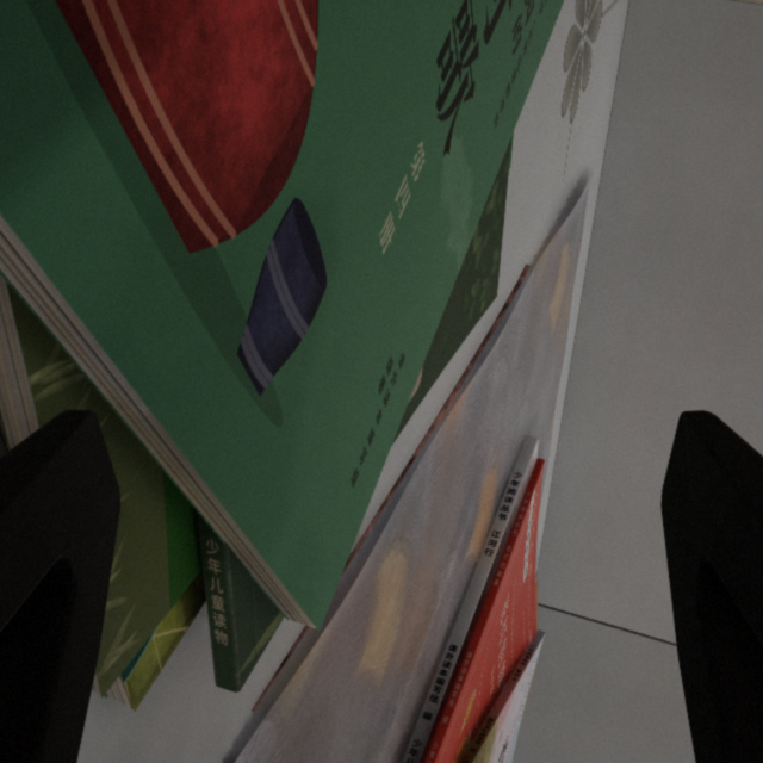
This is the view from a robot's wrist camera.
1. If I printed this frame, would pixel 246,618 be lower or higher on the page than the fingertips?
Lower.
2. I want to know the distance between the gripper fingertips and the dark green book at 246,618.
About 8.9 cm.
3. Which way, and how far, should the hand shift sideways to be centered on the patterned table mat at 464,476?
2.0 cm right.
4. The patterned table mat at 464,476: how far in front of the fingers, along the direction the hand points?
About 21.4 cm.
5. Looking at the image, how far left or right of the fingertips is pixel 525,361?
5.4 cm right.
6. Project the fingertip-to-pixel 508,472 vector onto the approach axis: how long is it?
About 29.3 cm.
